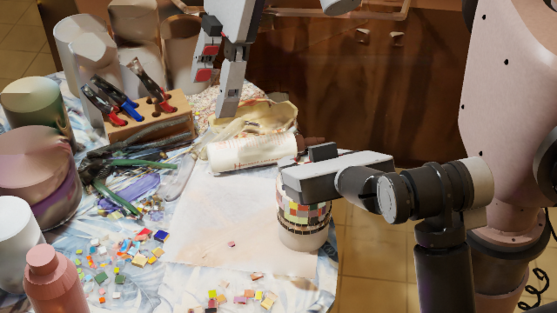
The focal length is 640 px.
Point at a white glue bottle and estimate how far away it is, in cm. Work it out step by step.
Pixel: (247, 151)
Edge pixels: (208, 158), (296, 144)
Size in the image = sqrt((296 - 208)^2 + (158 - 144)^2) = 89 px
Actual size: about 18.8 cm
Depth = focal length * actual size / size in the image = 640 * 18.8 / 89 = 135.2 cm
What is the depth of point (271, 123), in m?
1.444
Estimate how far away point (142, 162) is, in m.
1.353
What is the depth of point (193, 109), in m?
1.505
